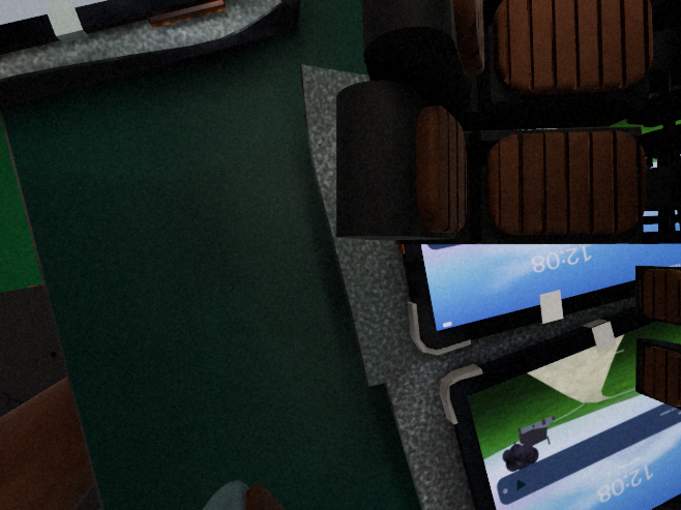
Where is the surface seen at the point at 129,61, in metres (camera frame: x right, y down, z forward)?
(-0.170, -0.157, 0.284)

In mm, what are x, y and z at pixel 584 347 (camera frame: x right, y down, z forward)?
(177, 67, 253)

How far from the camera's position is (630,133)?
2.33 inches

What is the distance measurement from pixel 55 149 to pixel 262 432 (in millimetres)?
300

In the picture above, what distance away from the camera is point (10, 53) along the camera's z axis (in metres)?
0.248

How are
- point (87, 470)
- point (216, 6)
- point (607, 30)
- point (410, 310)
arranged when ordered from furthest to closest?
point (87, 470) > point (216, 6) > point (410, 310) > point (607, 30)

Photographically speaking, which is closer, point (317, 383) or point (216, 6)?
point (216, 6)

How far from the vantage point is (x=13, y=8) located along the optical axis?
240 mm

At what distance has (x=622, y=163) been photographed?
5.7 centimetres

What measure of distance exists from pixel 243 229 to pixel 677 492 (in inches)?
16.06

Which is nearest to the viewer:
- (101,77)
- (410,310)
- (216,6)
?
(410,310)

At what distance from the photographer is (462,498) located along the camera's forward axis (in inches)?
9.88

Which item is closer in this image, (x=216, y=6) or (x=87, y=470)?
(x=216, y=6)

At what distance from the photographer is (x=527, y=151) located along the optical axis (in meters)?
0.059

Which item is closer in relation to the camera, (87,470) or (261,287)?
(261,287)

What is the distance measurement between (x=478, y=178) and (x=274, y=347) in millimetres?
296

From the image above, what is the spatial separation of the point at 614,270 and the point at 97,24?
16.38 inches

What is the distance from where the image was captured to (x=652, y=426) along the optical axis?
0.872 feet

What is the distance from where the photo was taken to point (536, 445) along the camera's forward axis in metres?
0.249

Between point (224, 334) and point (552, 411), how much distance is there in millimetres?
267

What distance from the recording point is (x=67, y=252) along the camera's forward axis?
298 mm

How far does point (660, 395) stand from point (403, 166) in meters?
0.140

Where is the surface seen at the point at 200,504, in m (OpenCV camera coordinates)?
(-0.122, 0.218, 0.322)
